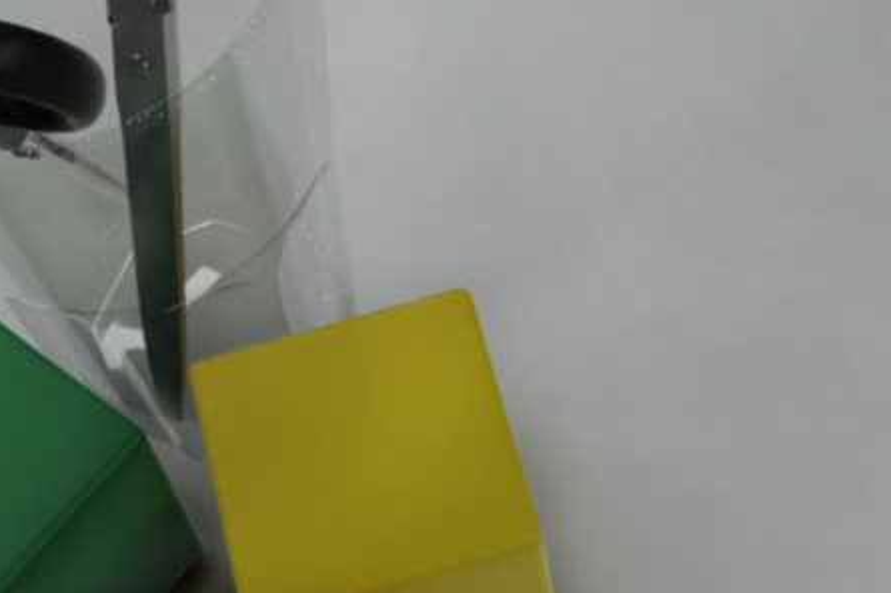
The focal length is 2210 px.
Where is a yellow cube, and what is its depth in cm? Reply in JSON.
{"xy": [417, 477], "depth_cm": 35.7}
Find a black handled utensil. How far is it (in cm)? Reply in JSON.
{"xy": [1, 103], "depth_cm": 31.4}
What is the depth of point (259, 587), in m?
0.354
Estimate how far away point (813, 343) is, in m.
0.409
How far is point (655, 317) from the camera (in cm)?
41.7
